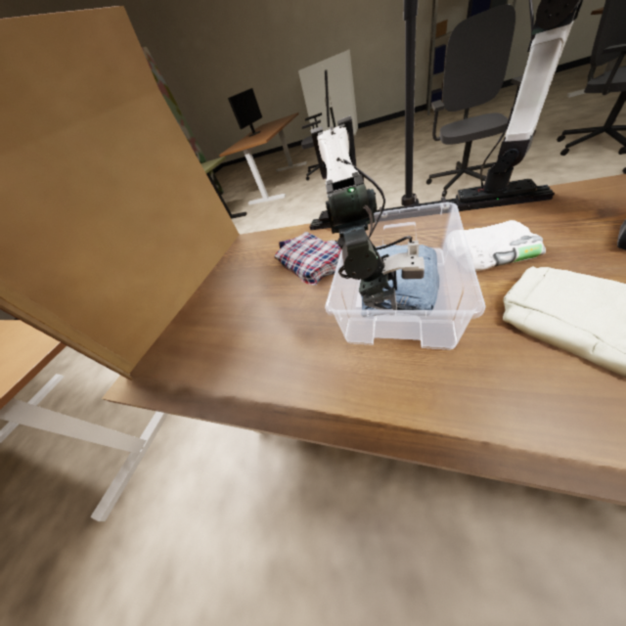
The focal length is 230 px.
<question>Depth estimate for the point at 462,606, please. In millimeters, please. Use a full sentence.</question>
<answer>From the viewpoint of this photo, the point at 462,606 is 699 mm away.</answer>
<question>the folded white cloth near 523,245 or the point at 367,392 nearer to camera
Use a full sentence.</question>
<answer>Between the folded white cloth near 523,245 and the point at 367,392, the lens is nearest to the point at 367,392.</answer>
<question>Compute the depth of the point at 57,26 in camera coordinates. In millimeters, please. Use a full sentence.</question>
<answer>The estimated depth of the point at 57,26 from the camera is 526 mm.</answer>
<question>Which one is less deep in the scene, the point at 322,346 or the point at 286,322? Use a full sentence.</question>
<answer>Out of the point at 322,346 and the point at 286,322, closest to the camera is the point at 322,346.</answer>
